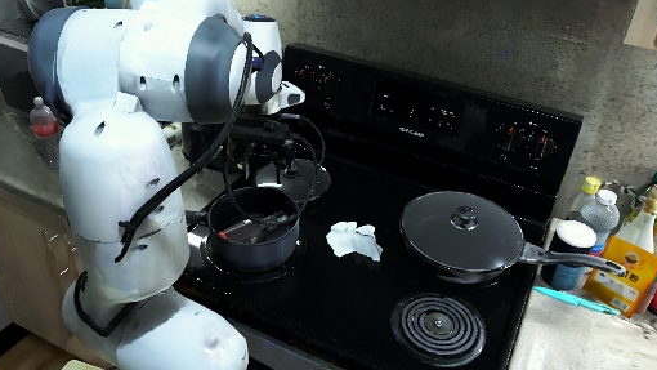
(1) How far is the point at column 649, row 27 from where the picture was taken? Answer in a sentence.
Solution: The camera is 33.9 in from the point at column 649, row 27.
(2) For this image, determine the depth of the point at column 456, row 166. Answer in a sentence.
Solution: The point at column 456, row 166 sits about 53.8 in away.
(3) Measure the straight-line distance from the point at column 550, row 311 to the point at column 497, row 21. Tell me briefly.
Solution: ~26.3 in
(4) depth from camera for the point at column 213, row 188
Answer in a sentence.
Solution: I'd say 58.7 in.
